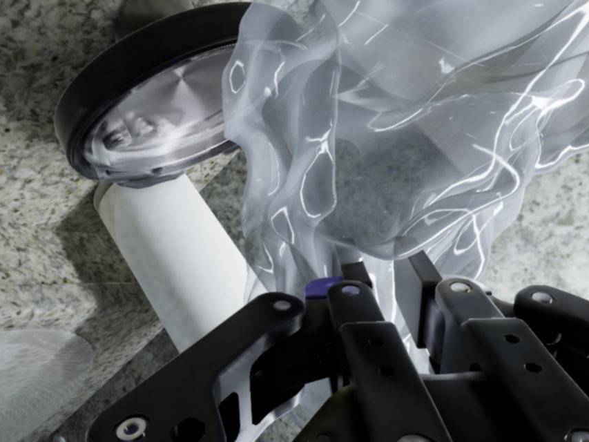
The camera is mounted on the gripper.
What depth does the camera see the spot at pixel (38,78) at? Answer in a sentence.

It's about 408 millimetres away.

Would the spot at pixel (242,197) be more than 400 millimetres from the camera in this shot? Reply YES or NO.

YES

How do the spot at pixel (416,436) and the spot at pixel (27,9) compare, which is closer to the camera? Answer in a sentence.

The spot at pixel (416,436) is in front.

